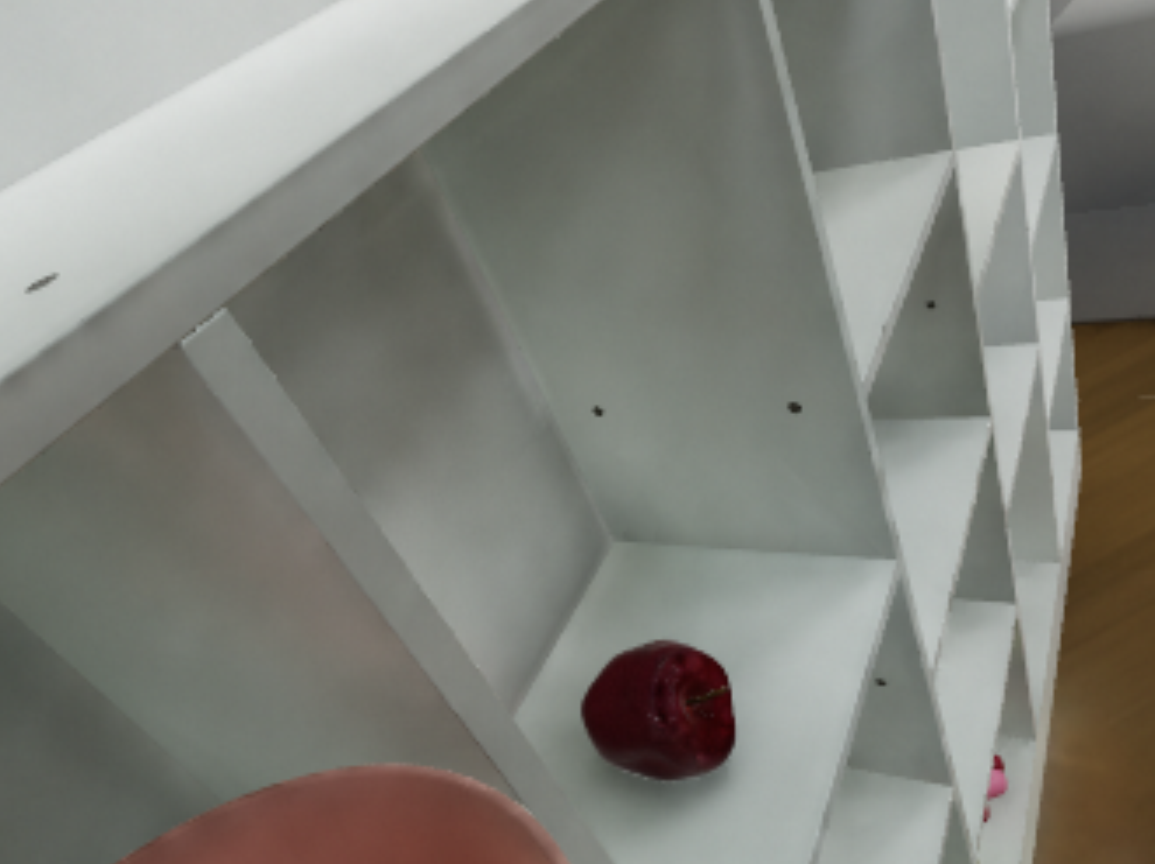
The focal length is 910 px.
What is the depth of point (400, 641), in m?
0.193
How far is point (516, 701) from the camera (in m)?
0.542
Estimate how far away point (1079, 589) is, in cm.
129.1
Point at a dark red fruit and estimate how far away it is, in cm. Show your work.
Location: (649, 694)
Edges: (581, 711), (735, 711)
Size in the image = 735 - 581 = 154 px
Real size ≈ 7.6 cm
Depth = focal length × real size / size in the image = 910 × 7.6 / 154 = 44.9 cm
